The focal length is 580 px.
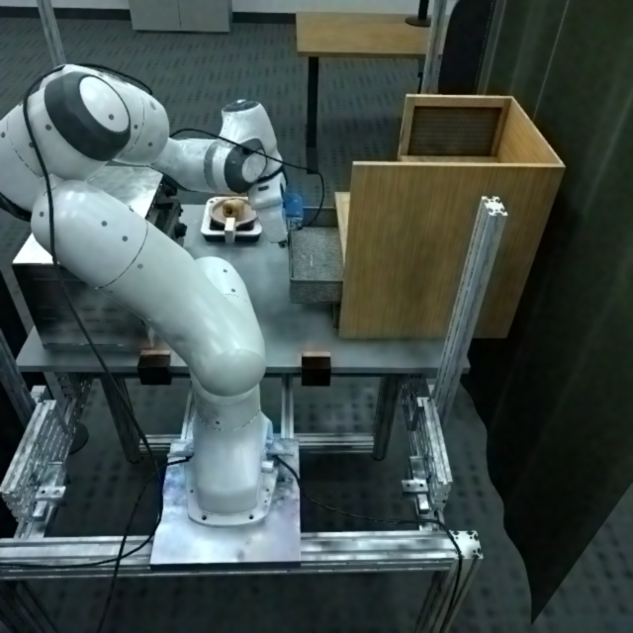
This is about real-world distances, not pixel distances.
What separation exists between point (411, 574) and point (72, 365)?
116.9 cm

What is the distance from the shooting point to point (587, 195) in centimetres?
102.5

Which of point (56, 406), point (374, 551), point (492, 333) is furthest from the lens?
point (492, 333)

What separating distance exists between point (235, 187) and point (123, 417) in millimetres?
1053

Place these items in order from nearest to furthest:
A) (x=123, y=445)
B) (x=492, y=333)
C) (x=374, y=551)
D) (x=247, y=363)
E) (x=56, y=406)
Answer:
(x=247, y=363) < (x=374, y=551) < (x=56, y=406) < (x=492, y=333) < (x=123, y=445)

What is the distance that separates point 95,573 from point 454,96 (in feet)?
3.703

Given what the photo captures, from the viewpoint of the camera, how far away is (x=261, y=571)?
101.9 centimetres

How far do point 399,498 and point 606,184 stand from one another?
1.281m

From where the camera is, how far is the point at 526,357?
127.2 cm

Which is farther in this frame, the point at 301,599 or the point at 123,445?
the point at 123,445

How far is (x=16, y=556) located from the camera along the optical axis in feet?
3.215

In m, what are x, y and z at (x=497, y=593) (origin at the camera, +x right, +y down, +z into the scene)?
(0.525, 0.807, 1.686)

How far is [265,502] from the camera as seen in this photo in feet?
3.319

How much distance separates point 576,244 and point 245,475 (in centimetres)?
70.9

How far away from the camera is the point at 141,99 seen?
0.813m

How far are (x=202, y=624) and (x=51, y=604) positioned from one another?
0.430 metres

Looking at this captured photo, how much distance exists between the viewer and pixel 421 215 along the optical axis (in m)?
1.025

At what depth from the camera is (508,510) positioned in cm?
137.9

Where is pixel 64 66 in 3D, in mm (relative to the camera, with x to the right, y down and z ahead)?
(-324, -321, 745)

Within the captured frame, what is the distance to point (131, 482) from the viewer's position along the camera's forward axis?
1.921 m

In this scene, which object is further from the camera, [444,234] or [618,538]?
[618,538]

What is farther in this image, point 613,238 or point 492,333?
point 492,333

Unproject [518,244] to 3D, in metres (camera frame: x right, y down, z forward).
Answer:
(0.376, -0.133, 1.076)
